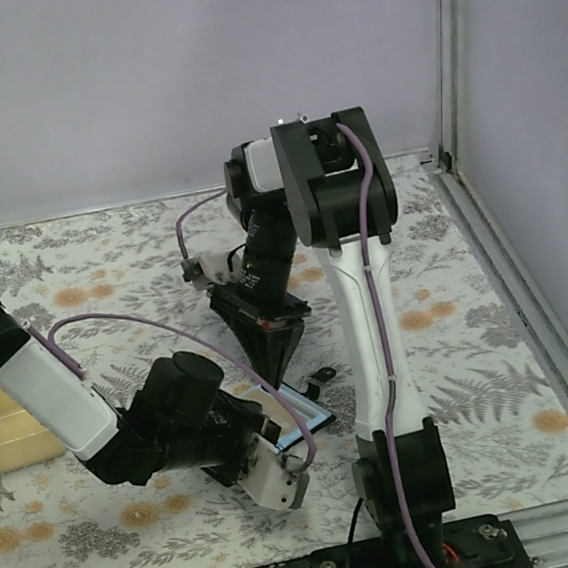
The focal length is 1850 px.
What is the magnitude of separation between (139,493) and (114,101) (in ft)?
2.035

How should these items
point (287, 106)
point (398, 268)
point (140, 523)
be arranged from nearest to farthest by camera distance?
point (140, 523) → point (398, 268) → point (287, 106)

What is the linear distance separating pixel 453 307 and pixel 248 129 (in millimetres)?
422

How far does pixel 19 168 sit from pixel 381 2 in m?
0.520

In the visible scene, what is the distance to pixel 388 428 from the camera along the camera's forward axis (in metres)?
1.755

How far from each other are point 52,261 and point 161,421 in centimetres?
58.2

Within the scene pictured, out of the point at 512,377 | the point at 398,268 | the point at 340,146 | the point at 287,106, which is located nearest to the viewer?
the point at 340,146

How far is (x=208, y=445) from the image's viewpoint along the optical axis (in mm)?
1891

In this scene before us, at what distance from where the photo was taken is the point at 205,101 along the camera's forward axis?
2.433 meters

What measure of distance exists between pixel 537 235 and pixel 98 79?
1.953 ft

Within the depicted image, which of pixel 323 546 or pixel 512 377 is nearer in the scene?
pixel 323 546

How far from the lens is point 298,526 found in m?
1.937

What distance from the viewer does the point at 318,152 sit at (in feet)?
5.922

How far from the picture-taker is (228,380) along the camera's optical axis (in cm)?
214.2

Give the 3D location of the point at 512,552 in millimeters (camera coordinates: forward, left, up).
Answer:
(1861, -230, -270)

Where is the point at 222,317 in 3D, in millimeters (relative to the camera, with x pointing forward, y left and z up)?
(2105, 70, -38)

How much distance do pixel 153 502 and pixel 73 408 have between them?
26.4 cm

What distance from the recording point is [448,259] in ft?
7.582

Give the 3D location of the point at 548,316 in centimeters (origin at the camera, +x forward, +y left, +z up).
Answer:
(227.9, -32.6, -4.0)

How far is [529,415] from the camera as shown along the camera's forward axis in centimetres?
206.0

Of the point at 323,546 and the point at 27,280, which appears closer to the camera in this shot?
the point at 323,546

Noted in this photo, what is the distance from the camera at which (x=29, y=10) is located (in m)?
2.297
